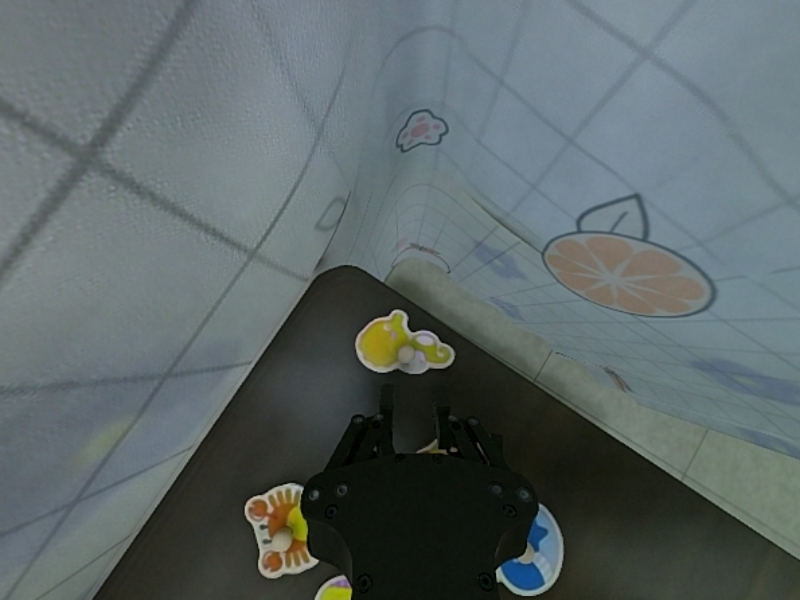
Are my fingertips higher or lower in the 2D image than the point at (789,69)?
lower
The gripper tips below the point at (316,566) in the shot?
no
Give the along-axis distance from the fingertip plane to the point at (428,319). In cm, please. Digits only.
5.3
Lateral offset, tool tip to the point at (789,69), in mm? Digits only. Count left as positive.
-174
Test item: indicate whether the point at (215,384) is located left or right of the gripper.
left
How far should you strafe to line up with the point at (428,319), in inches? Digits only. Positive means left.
-0.5
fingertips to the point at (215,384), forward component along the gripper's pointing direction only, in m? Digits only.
0.010
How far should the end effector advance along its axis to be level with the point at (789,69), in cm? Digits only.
2.1
